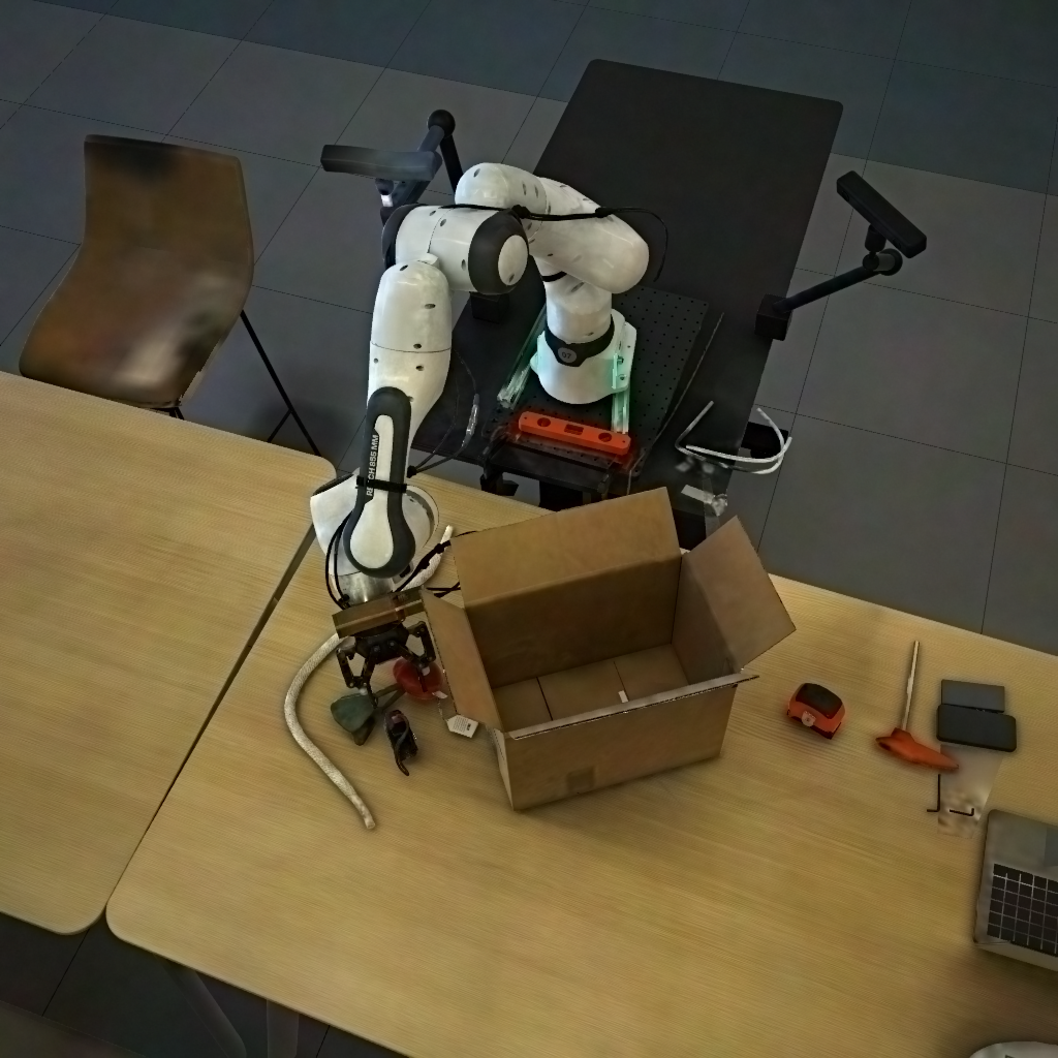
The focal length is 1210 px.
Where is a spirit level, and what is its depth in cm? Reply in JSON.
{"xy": [592, 440], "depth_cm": 212.5}
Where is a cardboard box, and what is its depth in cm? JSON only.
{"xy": [547, 612], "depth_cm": 177.9}
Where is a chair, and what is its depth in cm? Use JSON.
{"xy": [181, 241], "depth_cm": 282.8}
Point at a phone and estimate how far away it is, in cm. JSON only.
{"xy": [989, 729], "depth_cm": 185.3}
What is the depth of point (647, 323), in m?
2.322
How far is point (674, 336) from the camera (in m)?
2.302
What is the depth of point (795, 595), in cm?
201.3
